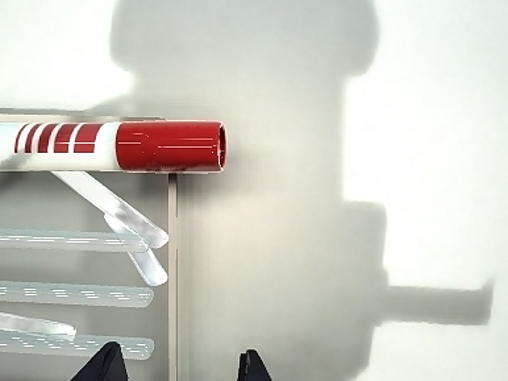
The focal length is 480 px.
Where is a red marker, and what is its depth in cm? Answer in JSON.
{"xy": [173, 144], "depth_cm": 13.5}
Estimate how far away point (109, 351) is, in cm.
10.4
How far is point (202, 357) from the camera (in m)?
0.18
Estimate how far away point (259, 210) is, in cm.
16.9
